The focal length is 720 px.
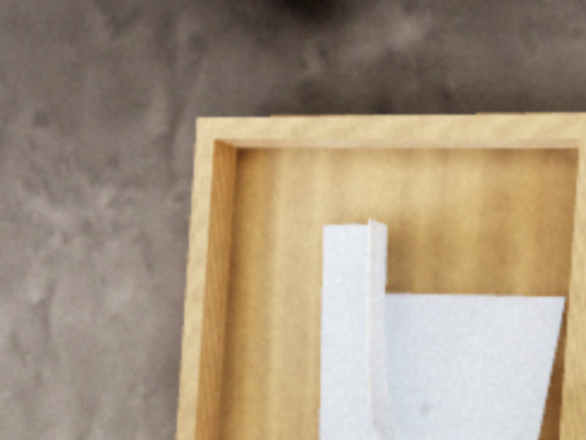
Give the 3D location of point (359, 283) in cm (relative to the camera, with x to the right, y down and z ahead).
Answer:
(2.4, 2.3, 25.8)

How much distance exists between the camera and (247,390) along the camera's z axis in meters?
0.285

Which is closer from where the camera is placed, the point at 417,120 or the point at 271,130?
the point at 417,120

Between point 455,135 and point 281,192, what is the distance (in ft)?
0.253

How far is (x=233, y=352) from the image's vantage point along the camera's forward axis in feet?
0.950

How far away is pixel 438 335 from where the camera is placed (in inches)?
9.89

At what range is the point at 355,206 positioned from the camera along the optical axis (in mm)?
272

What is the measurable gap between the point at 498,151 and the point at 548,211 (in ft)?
0.091

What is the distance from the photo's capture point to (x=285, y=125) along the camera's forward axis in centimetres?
26.8

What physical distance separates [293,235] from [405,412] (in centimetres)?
8.0

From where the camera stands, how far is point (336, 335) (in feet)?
0.868

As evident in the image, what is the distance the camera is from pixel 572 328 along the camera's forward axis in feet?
0.712

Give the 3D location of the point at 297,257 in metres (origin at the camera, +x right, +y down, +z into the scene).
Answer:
(0.002, 0.014, 0.281)

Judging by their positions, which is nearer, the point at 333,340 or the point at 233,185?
the point at 333,340

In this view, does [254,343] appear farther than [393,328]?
Yes

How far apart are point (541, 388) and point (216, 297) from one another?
12.8 cm

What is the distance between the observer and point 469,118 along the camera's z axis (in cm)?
23.8
